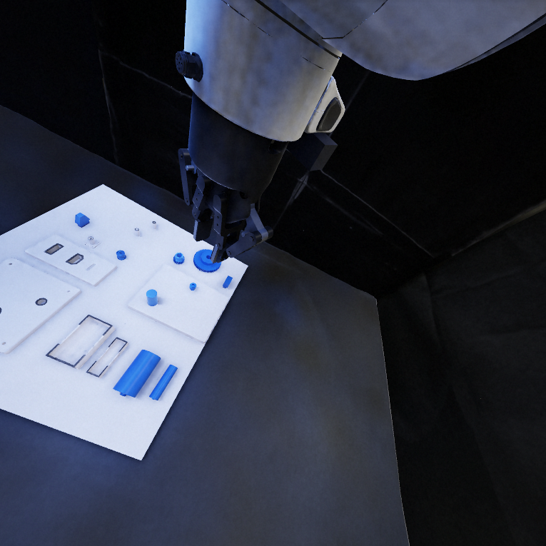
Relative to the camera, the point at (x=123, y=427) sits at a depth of 27 centimeters.
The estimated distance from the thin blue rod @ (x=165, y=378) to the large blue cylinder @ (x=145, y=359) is 4 centimeters.
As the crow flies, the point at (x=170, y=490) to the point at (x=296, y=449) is 20 centimeters.
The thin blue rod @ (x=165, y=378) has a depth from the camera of 31 centimeters.
